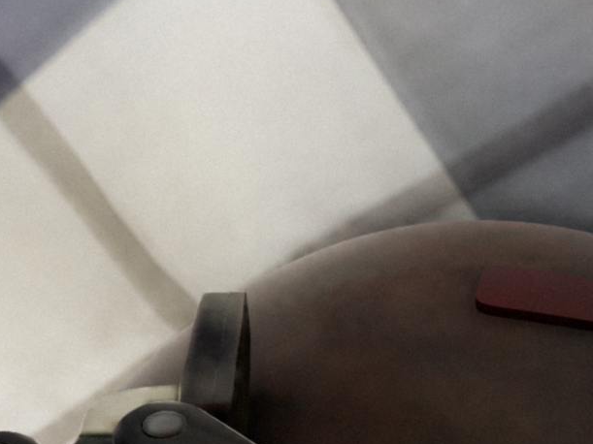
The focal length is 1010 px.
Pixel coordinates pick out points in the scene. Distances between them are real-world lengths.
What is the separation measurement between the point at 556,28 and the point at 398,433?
4.08 inches

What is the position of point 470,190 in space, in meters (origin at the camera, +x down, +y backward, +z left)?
(-0.007, -0.231, -0.040)

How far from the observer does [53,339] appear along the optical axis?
0.25 m

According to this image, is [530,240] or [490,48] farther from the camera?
[490,48]

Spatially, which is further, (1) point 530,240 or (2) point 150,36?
(2) point 150,36

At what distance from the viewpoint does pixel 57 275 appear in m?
0.25

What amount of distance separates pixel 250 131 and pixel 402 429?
0.11 metres

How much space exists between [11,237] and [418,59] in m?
0.10

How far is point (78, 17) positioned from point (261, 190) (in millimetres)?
58

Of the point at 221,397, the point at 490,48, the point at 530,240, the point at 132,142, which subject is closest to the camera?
the point at 221,397

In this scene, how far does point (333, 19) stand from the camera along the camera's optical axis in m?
0.22

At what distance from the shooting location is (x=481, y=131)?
0.23 m

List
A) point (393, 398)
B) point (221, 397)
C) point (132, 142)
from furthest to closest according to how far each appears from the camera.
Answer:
1. point (132, 142)
2. point (393, 398)
3. point (221, 397)

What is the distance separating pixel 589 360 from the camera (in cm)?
15.7

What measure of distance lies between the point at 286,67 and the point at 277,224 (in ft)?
0.13

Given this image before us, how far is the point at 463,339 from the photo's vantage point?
0.16 meters

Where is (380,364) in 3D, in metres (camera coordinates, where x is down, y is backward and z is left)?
(0.022, -0.159, -0.013)

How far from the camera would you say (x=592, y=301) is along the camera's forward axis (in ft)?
0.55

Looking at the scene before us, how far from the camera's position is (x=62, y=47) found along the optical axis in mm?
230

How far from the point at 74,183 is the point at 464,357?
11.9 cm

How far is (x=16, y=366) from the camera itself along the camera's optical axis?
0.837 feet

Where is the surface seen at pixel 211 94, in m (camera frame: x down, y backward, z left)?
(-0.029, -0.233, 0.020)
